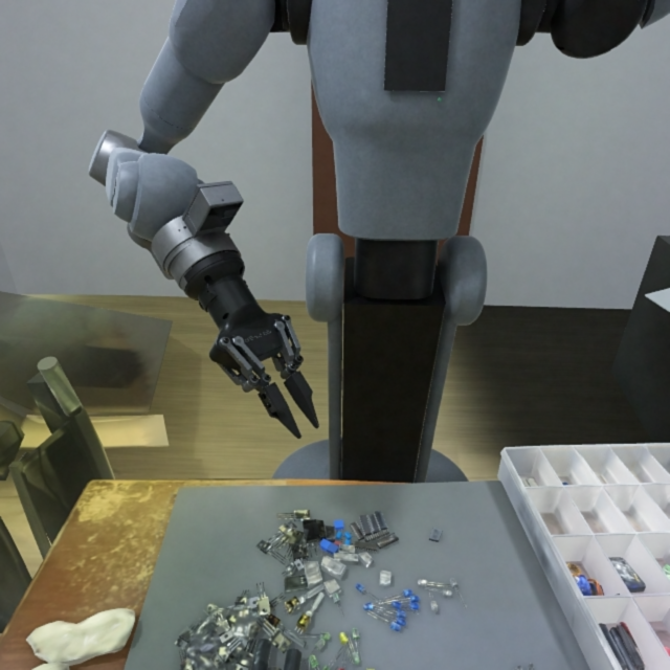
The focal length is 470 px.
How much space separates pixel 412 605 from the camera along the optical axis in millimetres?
449

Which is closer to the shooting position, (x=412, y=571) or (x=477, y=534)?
(x=412, y=571)

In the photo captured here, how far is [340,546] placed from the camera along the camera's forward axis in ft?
1.65

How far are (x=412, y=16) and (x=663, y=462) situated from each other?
624 mm

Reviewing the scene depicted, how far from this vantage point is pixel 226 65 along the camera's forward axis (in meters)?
0.60

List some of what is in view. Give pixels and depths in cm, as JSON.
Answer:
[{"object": "cream rectangular strip", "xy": [109, 437], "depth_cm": 137.4}, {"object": "gray mat", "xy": [525, 610], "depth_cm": 45.2}]

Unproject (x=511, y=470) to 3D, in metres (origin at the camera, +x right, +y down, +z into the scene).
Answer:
(0.211, 0.162, 0.563)

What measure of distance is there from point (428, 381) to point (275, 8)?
1.910 feet

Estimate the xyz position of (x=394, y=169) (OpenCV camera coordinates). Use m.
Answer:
(0.075, -0.211, 0.598)

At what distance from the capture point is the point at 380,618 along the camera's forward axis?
444mm

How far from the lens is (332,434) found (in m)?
0.92

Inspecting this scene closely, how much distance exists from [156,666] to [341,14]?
676 millimetres

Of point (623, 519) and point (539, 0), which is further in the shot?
point (539, 0)

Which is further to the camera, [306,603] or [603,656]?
[306,603]

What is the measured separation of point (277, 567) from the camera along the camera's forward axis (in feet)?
1.60

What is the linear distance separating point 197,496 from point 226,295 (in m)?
0.26

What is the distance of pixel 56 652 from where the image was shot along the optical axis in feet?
1.33

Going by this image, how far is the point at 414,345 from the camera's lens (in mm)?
759
